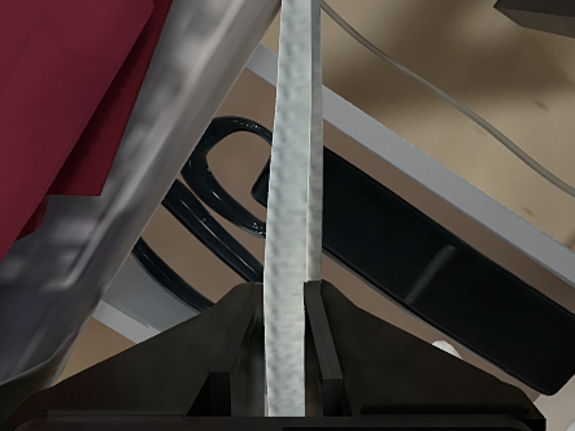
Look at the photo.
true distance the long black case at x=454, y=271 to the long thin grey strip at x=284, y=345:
144mm
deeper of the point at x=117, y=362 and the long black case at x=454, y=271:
The long black case at x=454, y=271
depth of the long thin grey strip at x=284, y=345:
162mm
